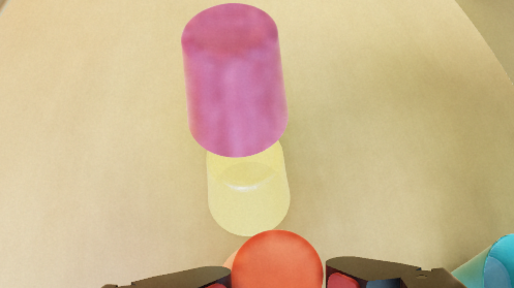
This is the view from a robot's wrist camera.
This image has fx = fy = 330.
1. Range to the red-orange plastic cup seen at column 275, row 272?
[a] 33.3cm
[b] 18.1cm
[b]
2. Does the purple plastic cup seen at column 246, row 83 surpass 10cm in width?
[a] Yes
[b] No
[b]
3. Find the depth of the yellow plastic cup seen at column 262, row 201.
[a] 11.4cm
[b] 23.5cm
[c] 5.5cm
[b]
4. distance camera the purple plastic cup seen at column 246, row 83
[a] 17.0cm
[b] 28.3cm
[a]
